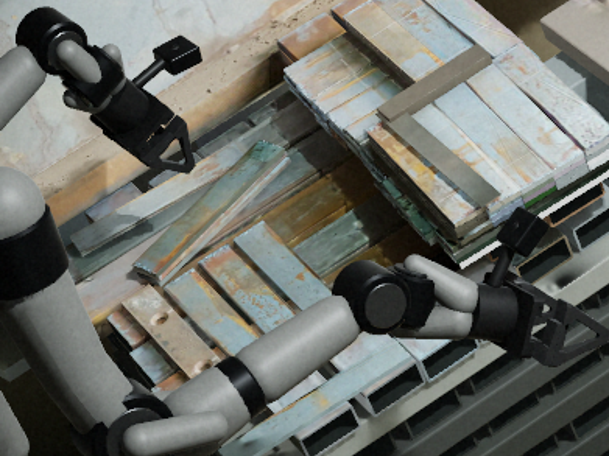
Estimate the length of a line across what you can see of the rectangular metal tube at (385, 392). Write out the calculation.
True size ≈ 7.6 cm
Endpoints: (364, 407), (420, 369)
Apparent size = √((420 - 364)² + (407 - 369)²) = 68 px
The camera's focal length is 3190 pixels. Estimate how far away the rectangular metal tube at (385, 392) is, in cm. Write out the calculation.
Distance from the camera = focal length · true size / apparent size = 3190 · 7.6 / 68 = 356.5 cm
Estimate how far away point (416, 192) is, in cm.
357.4
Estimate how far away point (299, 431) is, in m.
3.518
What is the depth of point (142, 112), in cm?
363.3
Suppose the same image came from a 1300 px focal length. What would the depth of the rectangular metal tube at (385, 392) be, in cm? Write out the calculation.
Distance from the camera = focal length · true size / apparent size = 1300 · 7.6 / 68 = 145.3 cm
